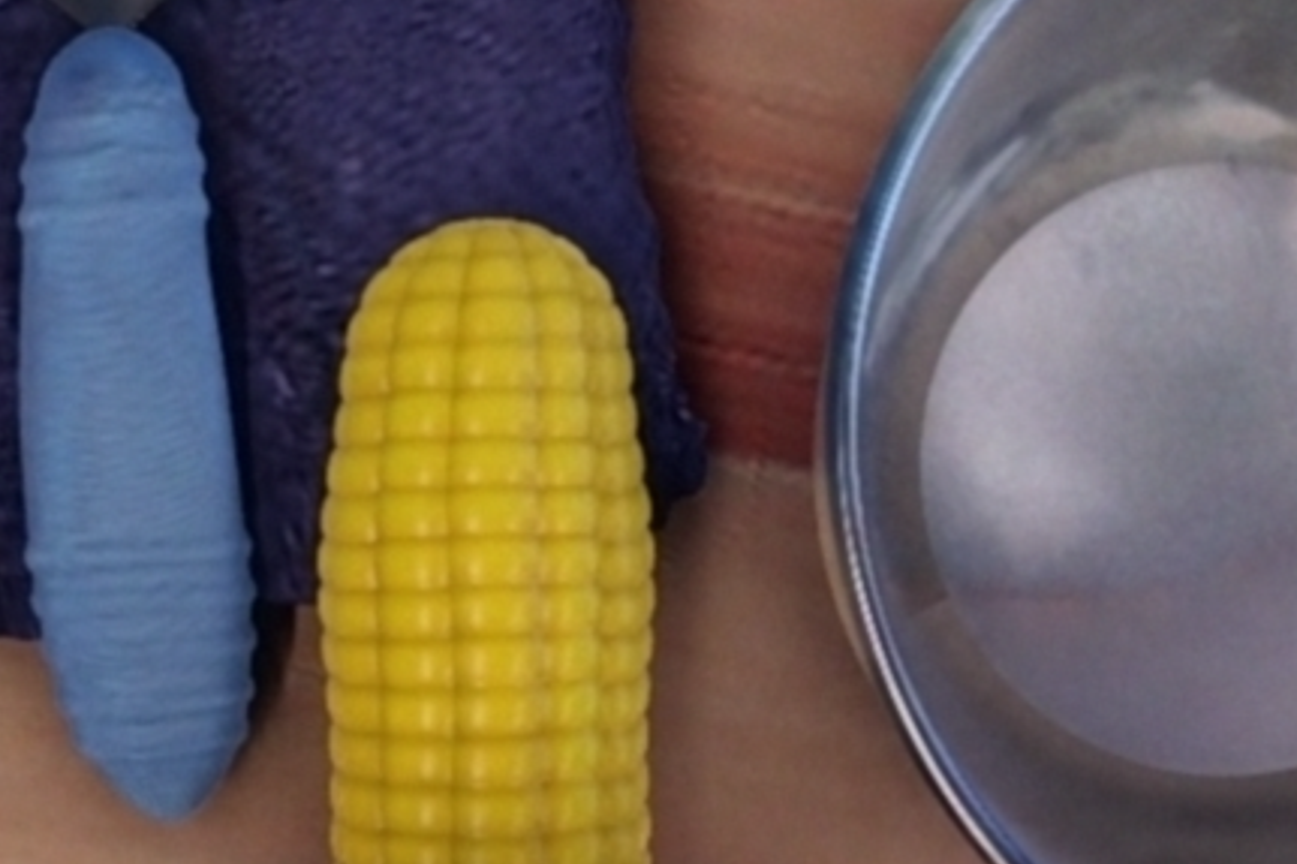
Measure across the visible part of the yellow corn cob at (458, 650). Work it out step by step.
Physical size ≈ 3.2 cm
Endpoints: (321, 650), (650, 650)
Apparent size = 650 - 321 = 329 px
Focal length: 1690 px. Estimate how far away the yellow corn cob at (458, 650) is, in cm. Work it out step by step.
Distance = focal length × physical size / apparent size = 1690 × 3.2 / 329 = 16.4 cm
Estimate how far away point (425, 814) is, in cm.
15.5
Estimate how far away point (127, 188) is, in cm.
17.1
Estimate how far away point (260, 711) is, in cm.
19.1
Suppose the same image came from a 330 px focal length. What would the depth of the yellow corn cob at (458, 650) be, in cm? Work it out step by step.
Distance = focal length × physical size / apparent size = 330 × 3.2 / 329 = 3.2 cm
